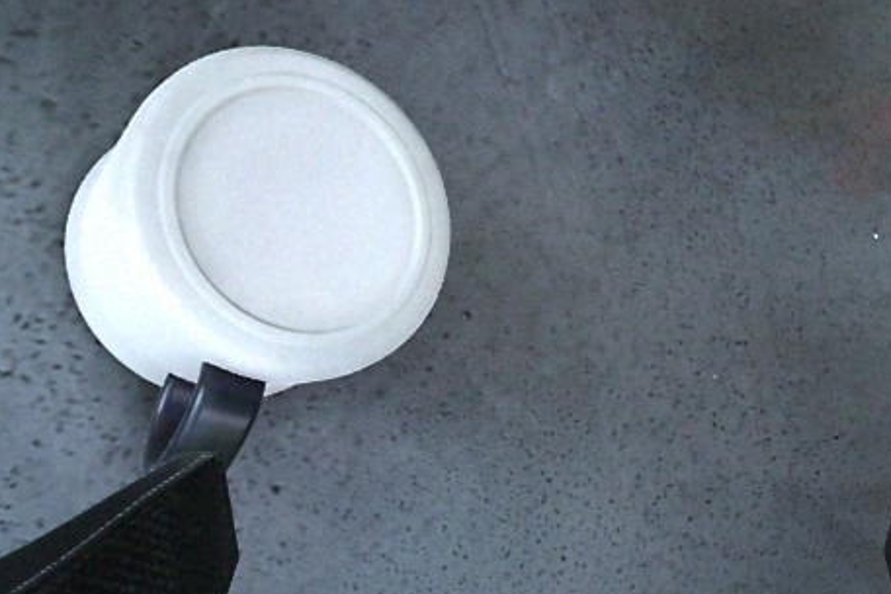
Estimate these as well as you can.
**Question:** Determine whether the gripper is lined up with the white cup at column 260, row 245 to a tolerance of 50 mm.
**Answer:** no

**Question:** How far are the gripper fingertips from the surface at column 698, row 548, in mm?
**Answer:** 300 mm

**Question:** Would the white cup at column 260, row 245 remain out ahead of the end effector after it moves 60 mm forward?
**Answer:** yes

**Question:** What is the remaining forward travel for the fingers to reach the surface at column 510, row 36, in mm?
**Answer:** 283 mm

